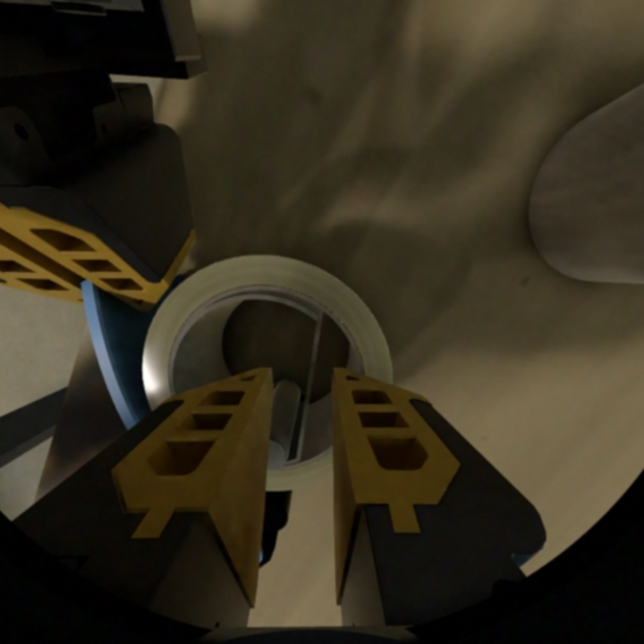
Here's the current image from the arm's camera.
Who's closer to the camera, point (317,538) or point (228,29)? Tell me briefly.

Should be point (228,29).

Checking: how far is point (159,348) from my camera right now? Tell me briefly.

Approximately 96 millimetres.

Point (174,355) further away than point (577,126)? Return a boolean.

False

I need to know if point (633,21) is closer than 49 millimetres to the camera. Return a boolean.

False

